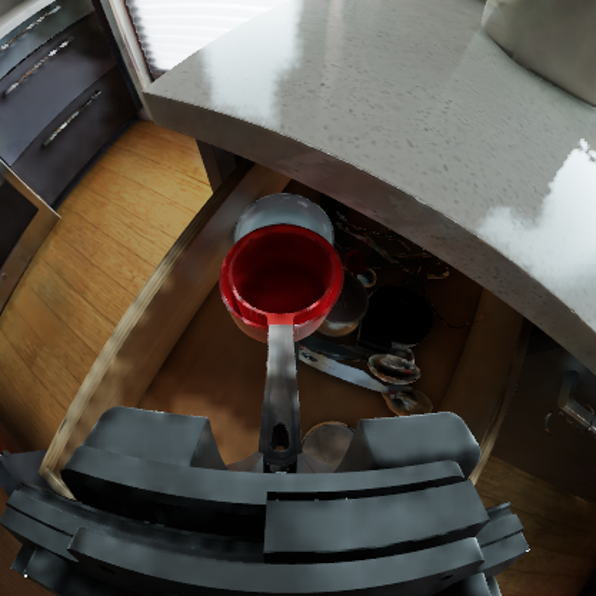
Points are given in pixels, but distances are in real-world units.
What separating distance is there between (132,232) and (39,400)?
2.713 ft

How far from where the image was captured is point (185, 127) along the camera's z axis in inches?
7.19

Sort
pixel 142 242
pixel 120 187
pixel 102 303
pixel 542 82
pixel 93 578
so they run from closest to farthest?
pixel 93 578 → pixel 542 82 → pixel 102 303 → pixel 142 242 → pixel 120 187

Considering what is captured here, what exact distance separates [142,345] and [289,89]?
204 millimetres

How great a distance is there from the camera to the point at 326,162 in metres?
0.152

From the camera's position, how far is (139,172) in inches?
47.81

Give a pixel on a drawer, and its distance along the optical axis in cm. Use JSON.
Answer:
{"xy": [83, 123], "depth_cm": 96.1}

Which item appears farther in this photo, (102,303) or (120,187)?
(120,187)

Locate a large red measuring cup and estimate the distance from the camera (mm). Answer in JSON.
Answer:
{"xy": [223, 279], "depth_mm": 174}

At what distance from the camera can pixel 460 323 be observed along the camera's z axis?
286 millimetres

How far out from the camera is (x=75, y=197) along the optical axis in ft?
3.826

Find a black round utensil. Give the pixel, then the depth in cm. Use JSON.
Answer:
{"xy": [398, 315], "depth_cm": 26.6}

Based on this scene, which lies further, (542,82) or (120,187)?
(120,187)

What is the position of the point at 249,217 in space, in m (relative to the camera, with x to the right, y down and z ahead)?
(-0.043, -0.072, 0.269)

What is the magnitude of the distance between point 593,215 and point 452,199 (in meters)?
0.148

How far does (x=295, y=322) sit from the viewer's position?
0.548ft

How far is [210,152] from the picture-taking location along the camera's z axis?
22.4cm

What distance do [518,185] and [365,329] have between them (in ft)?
0.558

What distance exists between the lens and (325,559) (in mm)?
27

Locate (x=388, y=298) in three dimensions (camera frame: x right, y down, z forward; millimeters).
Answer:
(81, 0, 268)
